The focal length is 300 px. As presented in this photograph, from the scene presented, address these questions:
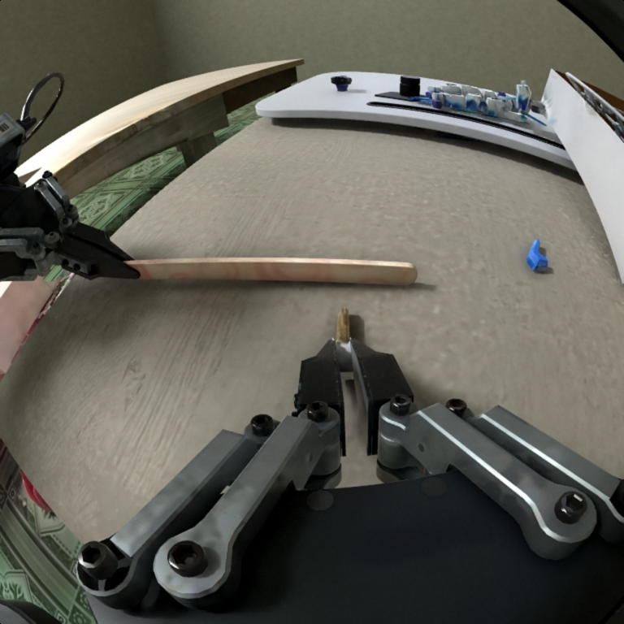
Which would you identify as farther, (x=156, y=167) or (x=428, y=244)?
(x=156, y=167)

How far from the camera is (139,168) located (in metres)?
1.034

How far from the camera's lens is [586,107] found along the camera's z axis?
15.9 centimetres

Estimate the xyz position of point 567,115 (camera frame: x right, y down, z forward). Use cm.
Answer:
(28.1, -21.6, 19.8)

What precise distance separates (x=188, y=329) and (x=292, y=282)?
6.3 cm

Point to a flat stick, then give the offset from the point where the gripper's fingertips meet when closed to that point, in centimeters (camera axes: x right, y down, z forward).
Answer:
(274,271), offset (-3.4, -3.6, 2.4)

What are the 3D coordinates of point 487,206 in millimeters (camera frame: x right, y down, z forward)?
(142, -85, 206)

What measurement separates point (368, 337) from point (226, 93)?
25.72 inches

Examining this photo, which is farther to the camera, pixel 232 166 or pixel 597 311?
pixel 232 166

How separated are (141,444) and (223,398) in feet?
0.151

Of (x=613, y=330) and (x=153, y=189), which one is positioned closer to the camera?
(x=613, y=330)

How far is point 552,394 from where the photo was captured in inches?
4.37

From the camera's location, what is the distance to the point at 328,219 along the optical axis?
20.3cm

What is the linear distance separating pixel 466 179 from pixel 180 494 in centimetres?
29.6

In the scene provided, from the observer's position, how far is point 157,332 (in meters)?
0.154

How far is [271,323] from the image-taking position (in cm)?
15.2

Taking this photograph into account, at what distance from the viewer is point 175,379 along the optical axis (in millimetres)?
135

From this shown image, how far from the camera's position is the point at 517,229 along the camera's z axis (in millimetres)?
187
